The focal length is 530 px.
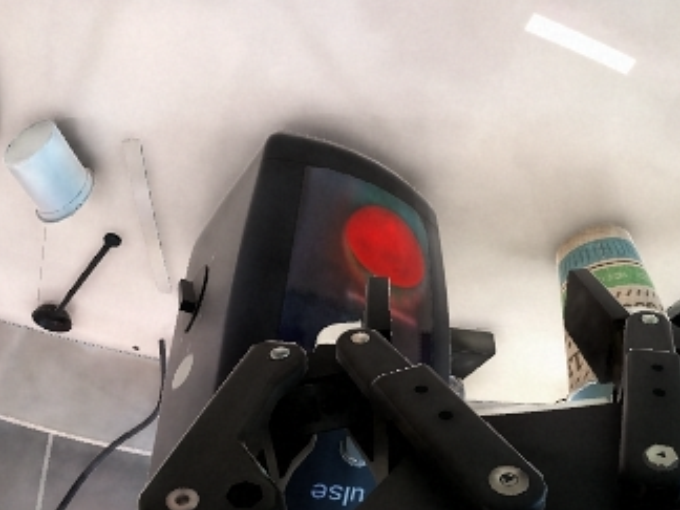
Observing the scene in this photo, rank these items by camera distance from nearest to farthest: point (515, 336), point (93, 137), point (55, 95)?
point (55, 95) → point (93, 137) → point (515, 336)

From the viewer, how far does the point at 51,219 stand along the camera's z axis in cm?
28.8

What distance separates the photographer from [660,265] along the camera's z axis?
38.2cm

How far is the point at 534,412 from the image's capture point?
9.5 centimetres

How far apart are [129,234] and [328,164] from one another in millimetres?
186

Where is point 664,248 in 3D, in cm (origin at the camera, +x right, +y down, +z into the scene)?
(25.3, -0.1, 36.3)

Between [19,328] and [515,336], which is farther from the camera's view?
[19,328]

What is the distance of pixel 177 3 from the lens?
0.712 feet

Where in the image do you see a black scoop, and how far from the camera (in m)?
(53, 320), 0.488 m

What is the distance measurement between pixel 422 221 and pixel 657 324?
0.174m

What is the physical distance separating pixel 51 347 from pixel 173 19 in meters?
0.433

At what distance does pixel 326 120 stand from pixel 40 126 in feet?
0.556

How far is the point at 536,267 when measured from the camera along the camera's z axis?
1.264 ft

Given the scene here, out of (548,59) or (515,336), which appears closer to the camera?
(548,59)

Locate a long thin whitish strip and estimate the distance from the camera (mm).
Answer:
[150, 234], 361 mm

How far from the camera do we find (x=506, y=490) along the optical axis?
6.8 centimetres

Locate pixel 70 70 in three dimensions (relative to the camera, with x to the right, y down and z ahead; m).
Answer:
(-0.147, -0.094, 0.248)

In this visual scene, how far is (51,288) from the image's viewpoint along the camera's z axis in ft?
1.453

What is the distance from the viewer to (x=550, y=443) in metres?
0.085
